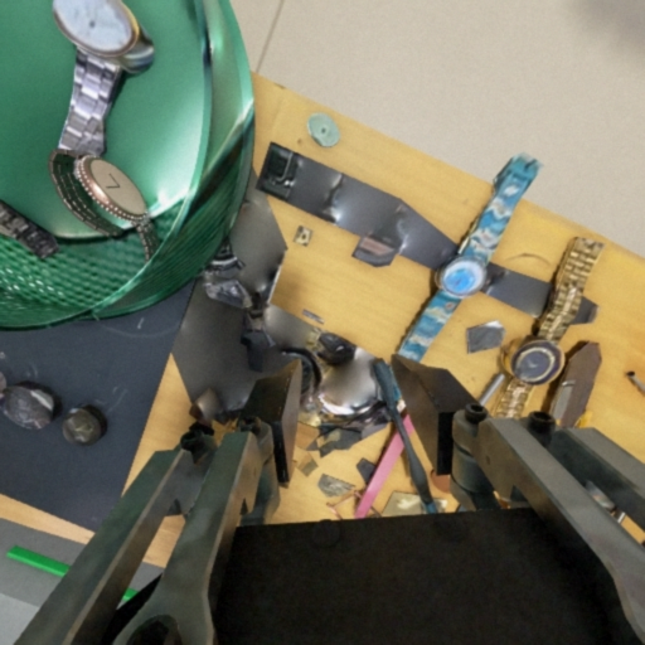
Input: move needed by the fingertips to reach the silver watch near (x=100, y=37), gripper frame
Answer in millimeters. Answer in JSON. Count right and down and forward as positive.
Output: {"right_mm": -130, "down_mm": -160, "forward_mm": 64}
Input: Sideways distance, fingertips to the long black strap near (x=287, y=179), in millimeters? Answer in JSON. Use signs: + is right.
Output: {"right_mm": -34}
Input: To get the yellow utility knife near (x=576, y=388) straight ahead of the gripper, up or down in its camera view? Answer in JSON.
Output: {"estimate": "down"}
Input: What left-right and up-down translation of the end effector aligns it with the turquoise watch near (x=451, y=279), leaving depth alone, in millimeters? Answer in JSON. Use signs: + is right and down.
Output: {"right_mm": 71, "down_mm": -31}
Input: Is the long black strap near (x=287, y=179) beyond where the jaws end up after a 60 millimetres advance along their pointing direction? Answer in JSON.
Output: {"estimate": true}
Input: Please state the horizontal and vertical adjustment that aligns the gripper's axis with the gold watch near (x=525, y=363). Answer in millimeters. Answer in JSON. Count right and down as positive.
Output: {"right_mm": 129, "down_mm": 27}
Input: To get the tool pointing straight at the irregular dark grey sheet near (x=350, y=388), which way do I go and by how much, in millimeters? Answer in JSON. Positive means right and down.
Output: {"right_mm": 10, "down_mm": 55}
